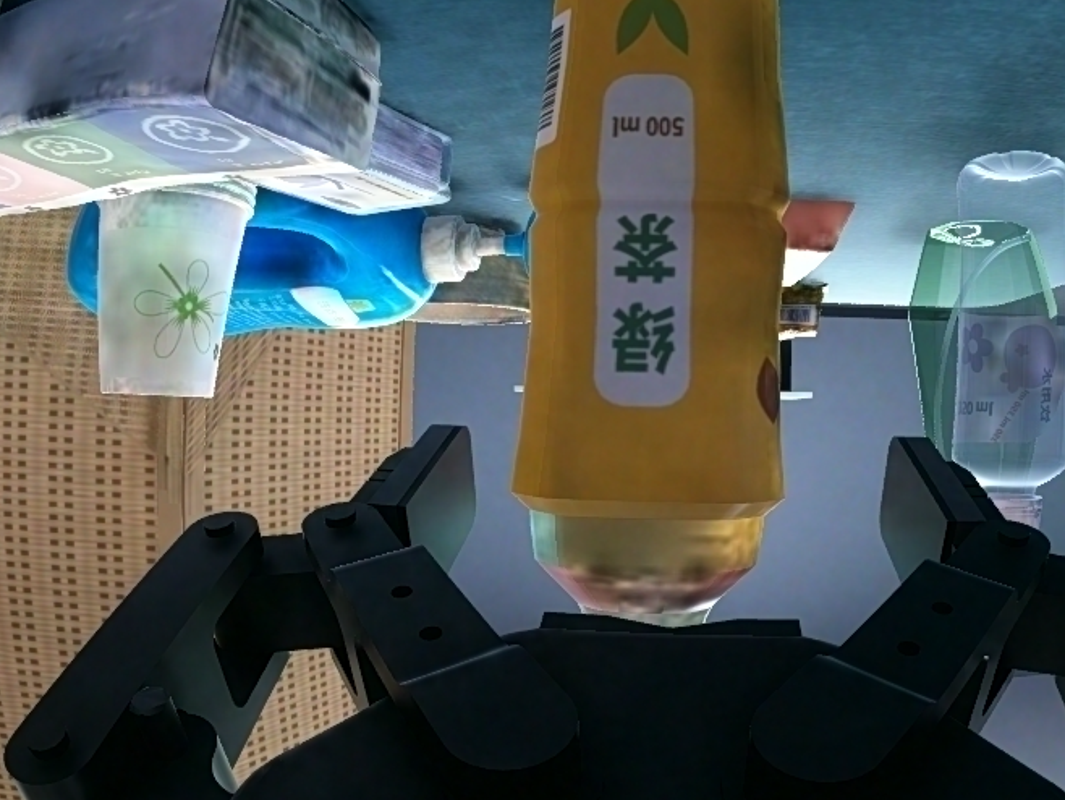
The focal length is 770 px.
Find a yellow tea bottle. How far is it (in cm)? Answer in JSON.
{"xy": [687, 180], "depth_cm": 15.9}
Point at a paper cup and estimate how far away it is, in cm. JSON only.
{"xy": [172, 285], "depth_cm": 26.8}
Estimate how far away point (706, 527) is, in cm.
15.9
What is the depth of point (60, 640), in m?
0.782
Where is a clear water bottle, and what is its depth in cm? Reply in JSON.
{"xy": [1020, 314], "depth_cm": 30.2}
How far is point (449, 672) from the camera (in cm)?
6.6
